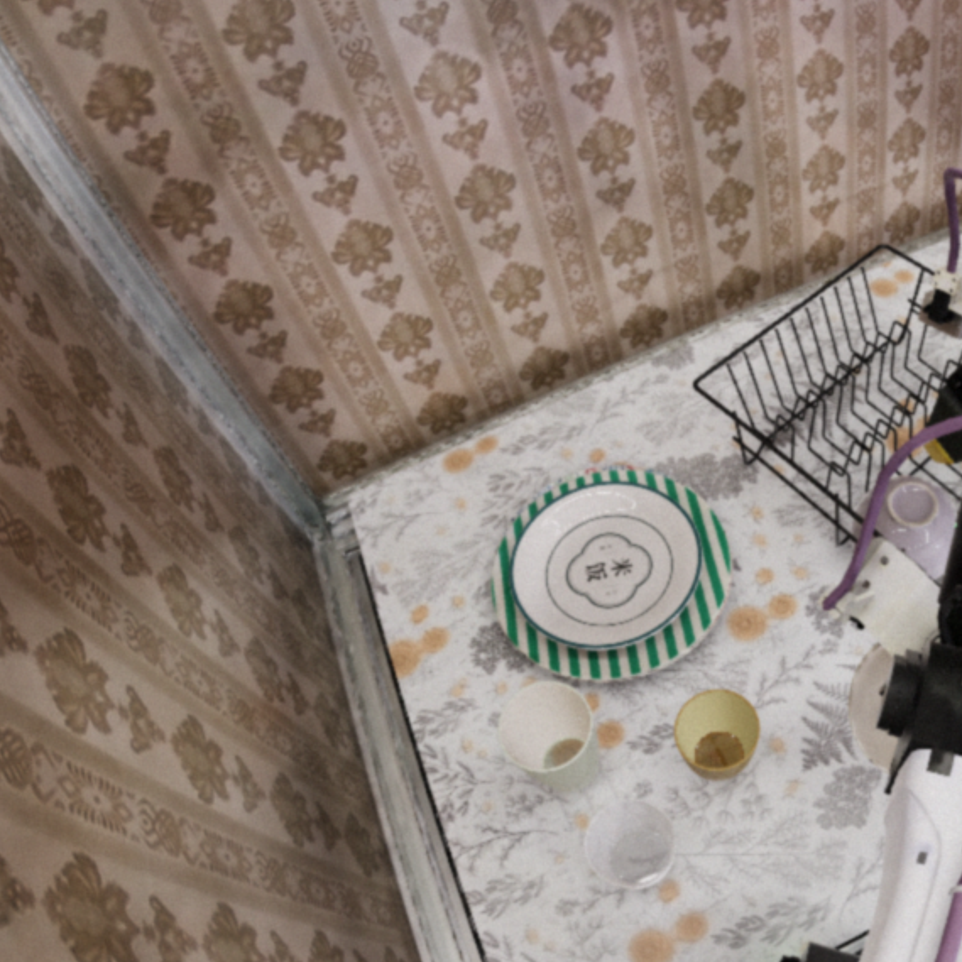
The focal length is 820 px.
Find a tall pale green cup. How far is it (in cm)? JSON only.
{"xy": [557, 746], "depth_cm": 76.7}
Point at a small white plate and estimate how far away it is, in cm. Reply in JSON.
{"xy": [638, 575], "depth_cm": 82.5}
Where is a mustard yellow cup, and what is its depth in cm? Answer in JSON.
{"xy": [722, 741], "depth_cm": 72.7}
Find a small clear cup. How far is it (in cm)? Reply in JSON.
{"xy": [633, 827], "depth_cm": 69.7}
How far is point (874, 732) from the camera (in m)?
0.587
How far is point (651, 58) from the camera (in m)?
0.748
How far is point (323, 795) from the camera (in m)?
0.717
